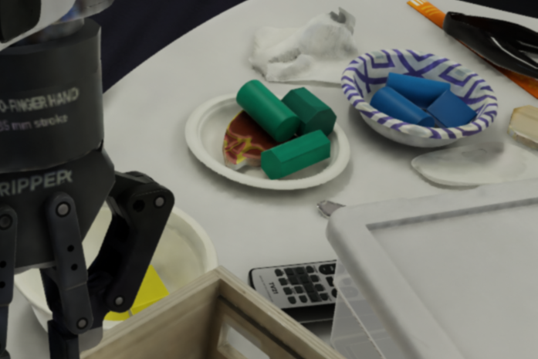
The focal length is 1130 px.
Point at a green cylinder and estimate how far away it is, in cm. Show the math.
Position in the image: (252, 92)
Edge pixels: (242, 85), (293, 135)
Apparent size = √((293 - 242)² + (135 - 85)²) = 71 px
Real size ≈ 6.6 cm
Distance from the camera = focal length · real size / apparent size = 1130 · 6.6 / 71 = 105.0 cm
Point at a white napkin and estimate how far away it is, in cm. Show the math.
Position in the image: (308, 49)
Edge pixels: (253, 45), (356, 45)
Apparent size = 356 - 253 = 103 px
Real size ≈ 10.9 cm
Distance from the camera = focal length · real size / apparent size = 1130 · 10.9 / 103 = 119.6 cm
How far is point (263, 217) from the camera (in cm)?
97.2
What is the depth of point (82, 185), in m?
0.470
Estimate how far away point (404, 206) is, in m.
0.800
